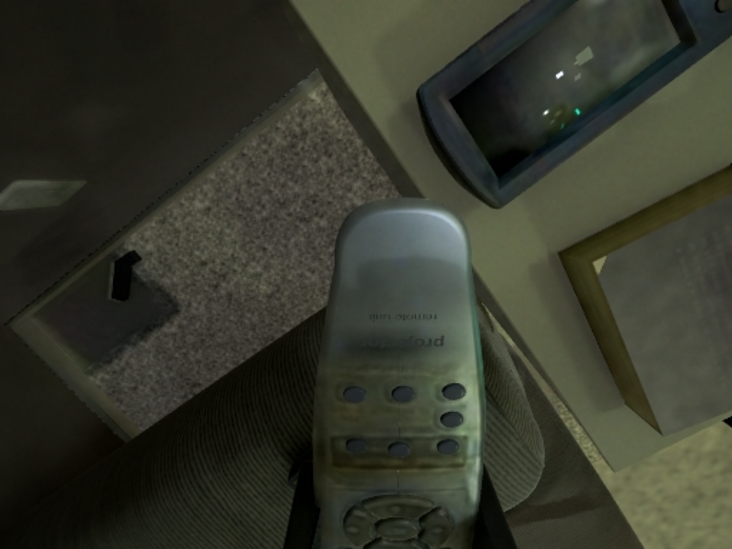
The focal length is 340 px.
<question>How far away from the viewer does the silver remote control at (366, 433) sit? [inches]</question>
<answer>3.3in</answer>
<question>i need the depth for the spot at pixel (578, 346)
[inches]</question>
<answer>7.6in</answer>
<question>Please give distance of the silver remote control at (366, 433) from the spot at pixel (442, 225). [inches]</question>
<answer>2.1in</answer>
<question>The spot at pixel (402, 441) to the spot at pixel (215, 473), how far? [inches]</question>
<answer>12.3in</answer>
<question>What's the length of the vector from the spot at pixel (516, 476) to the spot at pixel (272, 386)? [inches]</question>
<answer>9.6in</answer>
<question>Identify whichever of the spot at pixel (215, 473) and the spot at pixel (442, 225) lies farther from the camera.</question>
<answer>the spot at pixel (215, 473)</answer>
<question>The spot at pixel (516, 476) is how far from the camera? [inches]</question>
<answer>12.5in</answer>
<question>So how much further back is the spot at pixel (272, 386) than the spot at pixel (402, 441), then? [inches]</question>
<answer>9.5in</answer>
